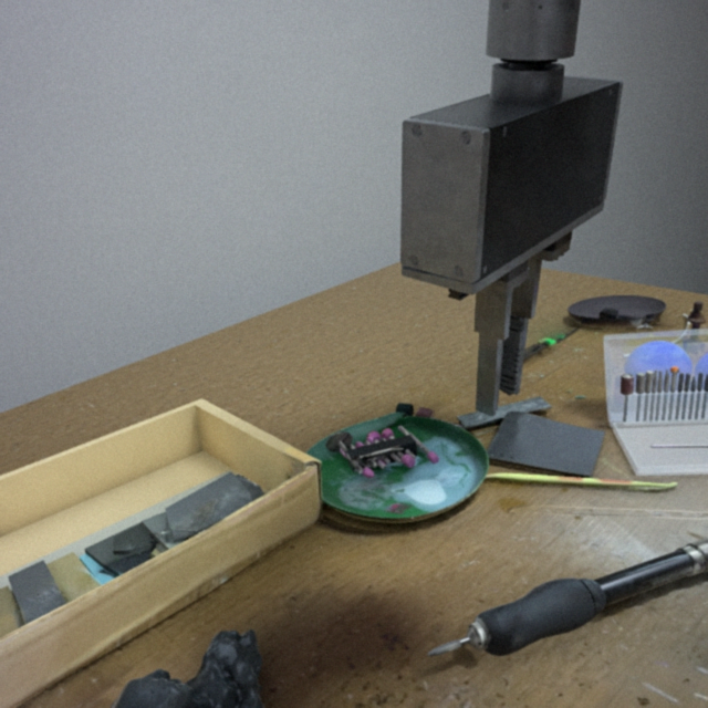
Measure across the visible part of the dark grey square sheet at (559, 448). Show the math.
Real size ≈ 7.0 cm
Edges: (495, 433), (597, 457)
Size in pixels = sqrt((597 - 495)^2 + (457 - 433)^2) = 105 px
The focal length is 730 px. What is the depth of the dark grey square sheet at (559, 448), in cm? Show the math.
Distance = focal length * real size / size in pixels = 730 * 7.0 / 105 = 48.7 cm
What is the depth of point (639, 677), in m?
0.332
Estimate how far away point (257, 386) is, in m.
0.649
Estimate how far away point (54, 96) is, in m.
0.700
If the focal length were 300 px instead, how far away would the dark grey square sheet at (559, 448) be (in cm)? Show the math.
Distance = focal length * real size / size in pixels = 300 * 7.0 / 105 = 20.0 cm
